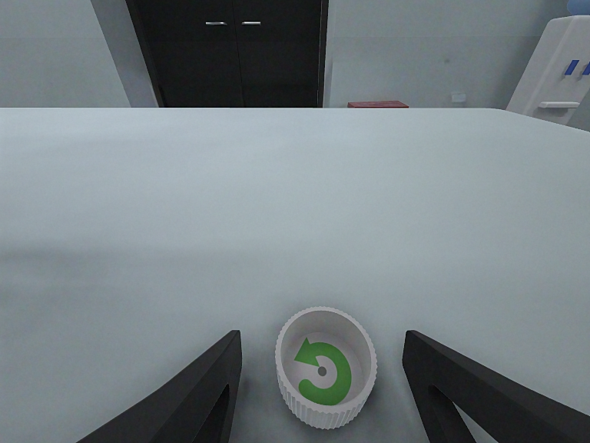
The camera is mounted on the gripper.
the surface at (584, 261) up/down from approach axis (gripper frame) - 0.7 cm up
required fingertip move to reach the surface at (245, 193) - 5.1 cm left, 3.5 cm up, 12.8 cm forward
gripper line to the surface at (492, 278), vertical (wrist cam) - 0.2 cm up
